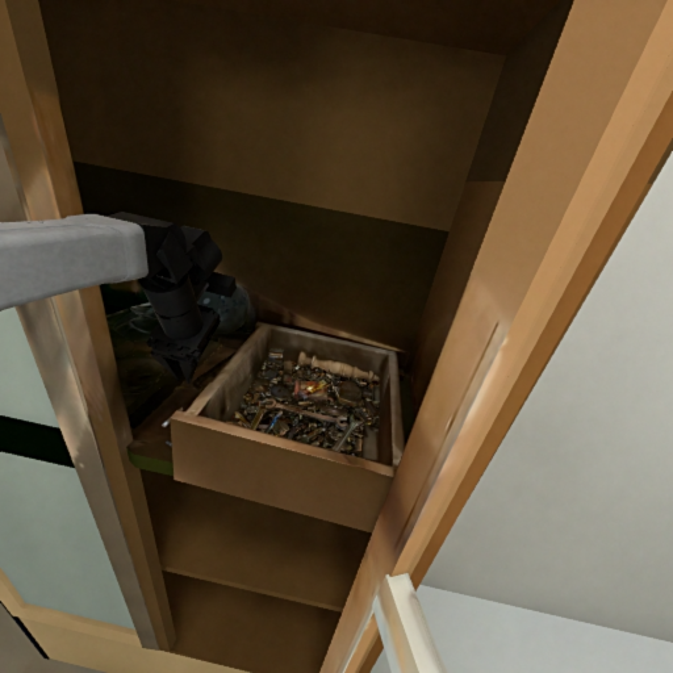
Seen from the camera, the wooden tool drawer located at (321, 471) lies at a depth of 38.7 centimeters.
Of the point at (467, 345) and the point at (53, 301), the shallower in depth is the point at (467, 345).
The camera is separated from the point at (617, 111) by 15.2 centimeters.
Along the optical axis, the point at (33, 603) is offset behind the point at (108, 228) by 54.3 centimeters.
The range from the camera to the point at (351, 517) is 42.0 centimeters.
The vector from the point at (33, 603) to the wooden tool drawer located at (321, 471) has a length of 107.1 centimeters.
